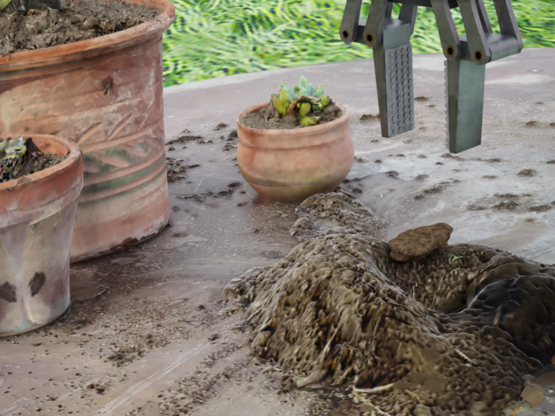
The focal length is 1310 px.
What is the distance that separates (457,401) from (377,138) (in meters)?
0.520

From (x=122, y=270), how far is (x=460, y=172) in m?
0.314

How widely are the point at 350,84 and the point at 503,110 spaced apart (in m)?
0.248

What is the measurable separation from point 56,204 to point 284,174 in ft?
0.812

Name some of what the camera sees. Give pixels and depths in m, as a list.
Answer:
- round orange pot (288, 142): 0.986 m

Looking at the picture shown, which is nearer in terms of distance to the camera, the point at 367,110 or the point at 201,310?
the point at 201,310

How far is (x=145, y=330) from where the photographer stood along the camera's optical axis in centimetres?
80.4

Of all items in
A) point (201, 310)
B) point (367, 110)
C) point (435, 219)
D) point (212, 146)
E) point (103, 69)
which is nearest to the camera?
point (201, 310)

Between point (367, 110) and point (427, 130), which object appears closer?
point (427, 130)

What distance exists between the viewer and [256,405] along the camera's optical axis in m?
0.702

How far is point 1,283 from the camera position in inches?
31.34

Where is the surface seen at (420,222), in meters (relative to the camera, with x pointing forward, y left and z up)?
(0.955, -0.104, -0.011)

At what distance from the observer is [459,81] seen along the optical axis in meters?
0.742

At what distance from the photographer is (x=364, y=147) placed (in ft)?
3.780

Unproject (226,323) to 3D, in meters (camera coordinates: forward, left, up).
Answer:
(0.803, 0.031, -0.070)

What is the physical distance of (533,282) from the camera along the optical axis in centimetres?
76.5

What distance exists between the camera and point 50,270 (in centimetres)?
81.2

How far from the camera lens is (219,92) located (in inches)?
56.07
